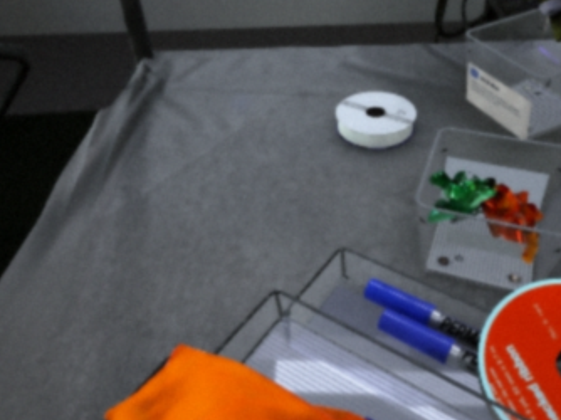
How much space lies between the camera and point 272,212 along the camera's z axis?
18.85 inches

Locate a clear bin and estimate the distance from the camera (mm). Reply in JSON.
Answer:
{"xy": [528, 91], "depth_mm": 443}

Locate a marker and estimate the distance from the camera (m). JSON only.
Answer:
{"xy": [434, 345], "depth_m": 0.341}

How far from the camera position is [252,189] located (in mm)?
504

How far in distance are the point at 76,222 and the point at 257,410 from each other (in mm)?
335

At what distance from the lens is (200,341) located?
0.384m

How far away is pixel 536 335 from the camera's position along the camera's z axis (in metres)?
0.303

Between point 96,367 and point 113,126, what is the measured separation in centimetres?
31.1

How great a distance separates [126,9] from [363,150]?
1.187 feet

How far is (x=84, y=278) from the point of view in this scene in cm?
43.3

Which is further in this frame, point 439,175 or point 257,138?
point 257,138

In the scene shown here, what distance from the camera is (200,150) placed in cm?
55.7

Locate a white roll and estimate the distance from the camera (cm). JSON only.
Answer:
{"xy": [353, 115], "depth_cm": 55.0}

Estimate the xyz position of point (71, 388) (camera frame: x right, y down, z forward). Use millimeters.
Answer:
(-138, 118, 365)

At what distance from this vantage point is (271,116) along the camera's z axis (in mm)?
596

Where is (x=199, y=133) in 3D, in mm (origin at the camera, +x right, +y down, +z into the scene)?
(-89, -84, 580)

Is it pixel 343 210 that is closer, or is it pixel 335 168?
pixel 343 210

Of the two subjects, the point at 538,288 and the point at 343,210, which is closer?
the point at 538,288

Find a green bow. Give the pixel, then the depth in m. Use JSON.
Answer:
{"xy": [471, 197], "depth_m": 0.391}

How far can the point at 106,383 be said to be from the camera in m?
0.365

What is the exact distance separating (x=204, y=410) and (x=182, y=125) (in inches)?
16.79
